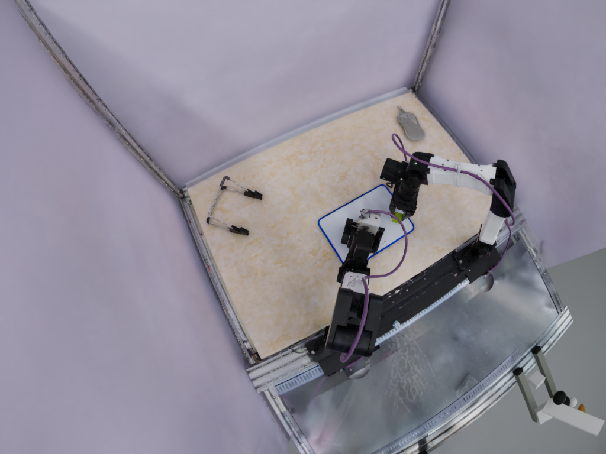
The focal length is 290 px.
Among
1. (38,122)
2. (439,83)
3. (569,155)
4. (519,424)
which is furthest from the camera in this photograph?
(519,424)

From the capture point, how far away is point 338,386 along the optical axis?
0.843 metres

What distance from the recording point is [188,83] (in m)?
0.708

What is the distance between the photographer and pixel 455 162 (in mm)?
658

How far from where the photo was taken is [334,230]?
100.9 centimetres

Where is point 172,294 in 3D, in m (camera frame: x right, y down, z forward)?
(-0.321, 0.165, 0.650)

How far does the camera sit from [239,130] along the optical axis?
3.287 ft

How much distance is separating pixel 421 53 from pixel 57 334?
145.3cm

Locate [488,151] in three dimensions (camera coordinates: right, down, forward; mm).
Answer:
(785, -322, 1022)

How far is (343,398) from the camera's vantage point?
2.720 feet

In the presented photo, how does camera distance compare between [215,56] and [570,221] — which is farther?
[570,221]

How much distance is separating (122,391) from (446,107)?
4.773 ft

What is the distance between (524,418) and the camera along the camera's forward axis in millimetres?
1299

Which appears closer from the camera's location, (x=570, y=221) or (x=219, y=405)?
(x=219, y=405)

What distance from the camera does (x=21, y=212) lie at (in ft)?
0.818

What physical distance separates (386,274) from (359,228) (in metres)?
0.172

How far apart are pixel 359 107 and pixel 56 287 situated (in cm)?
123.8
